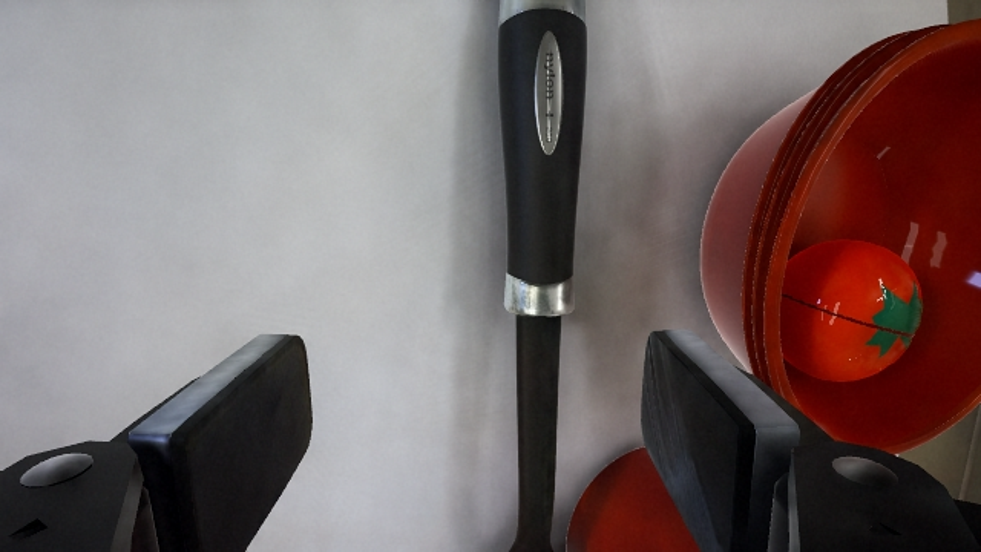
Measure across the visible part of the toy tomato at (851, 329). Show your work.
Real size ≈ 5.5 cm
Edge pixels: (851, 241), (851, 379)
Apparent size = 379 − 241 = 138 px
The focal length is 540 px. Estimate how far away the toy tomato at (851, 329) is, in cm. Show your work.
Depth = focal length × real size / apparent size = 540 × 5.5 / 138 = 21.5 cm
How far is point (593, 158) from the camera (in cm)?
21.3
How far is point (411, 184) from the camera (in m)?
0.187
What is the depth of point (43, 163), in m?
0.147
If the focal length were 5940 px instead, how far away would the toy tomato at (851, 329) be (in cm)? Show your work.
Depth = focal length × real size / apparent size = 5940 × 5.5 / 138 = 236.7 cm
